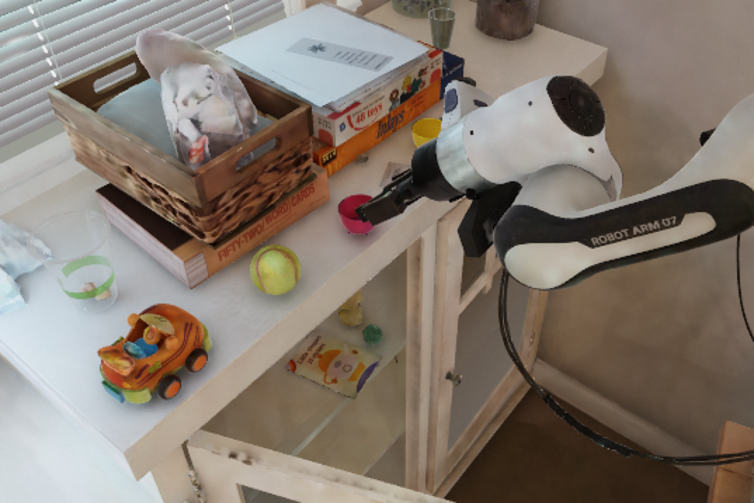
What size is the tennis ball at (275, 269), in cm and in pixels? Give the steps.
Actual size ≈ 6.3 cm
Edge pixels: (275, 244), (275, 294)
Size in the image = 294 - 244 = 50 px
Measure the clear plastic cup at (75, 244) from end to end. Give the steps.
Actual size ≈ 12.4 cm
Edge pixels: (51, 216), (117, 293)
Size in the image = sqrt((117 - 51)^2 + (293 - 216)^2) = 101 px
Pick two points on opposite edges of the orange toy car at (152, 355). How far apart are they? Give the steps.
Actual size ≈ 8.4 cm
Edge pixels: (129, 332), (180, 384)
Size in the image = sqrt((180 - 129)^2 + (384 - 332)^2) = 73 px
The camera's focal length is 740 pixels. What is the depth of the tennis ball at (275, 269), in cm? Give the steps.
Depth = focal length * actual size / size in the image = 740 * 6.3 / 50 = 93.2 cm
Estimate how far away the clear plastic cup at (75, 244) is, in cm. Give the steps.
Depth = focal length * actual size / size in the image = 740 * 12.4 / 101 = 90.9 cm
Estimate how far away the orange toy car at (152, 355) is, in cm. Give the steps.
Depth = focal length * actual size / size in the image = 740 * 8.4 / 73 = 85.2 cm
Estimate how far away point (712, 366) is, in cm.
172.1
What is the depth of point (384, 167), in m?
1.152
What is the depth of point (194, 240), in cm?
94.6
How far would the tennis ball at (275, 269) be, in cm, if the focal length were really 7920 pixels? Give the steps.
Depth = focal length * actual size / size in the image = 7920 * 6.3 / 50 = 997.9 cm
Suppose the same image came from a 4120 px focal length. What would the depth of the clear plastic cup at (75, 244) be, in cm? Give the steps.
Depth = focal length * actual size / size in the image = 4120 * 12.4 / 101 = 505.8 cm
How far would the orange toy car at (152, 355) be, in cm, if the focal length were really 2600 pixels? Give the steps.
Depth = focal length * actual size / size in the image = 2600 * 8.4 / 73 = 299.2 cm
